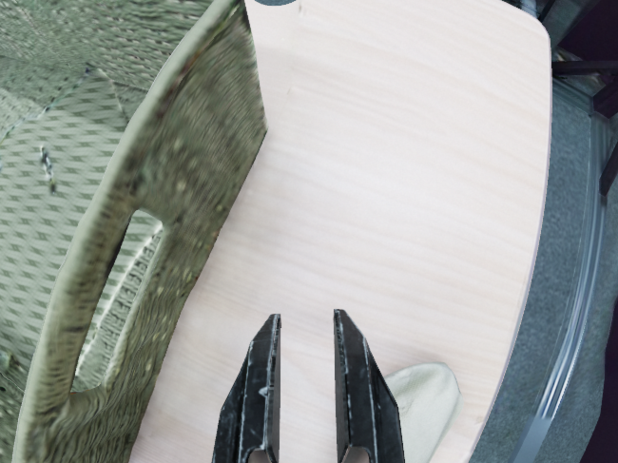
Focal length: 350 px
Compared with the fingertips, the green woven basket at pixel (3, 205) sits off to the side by 24.5 cm to the left.
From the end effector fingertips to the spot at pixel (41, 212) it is 21.8 cm.
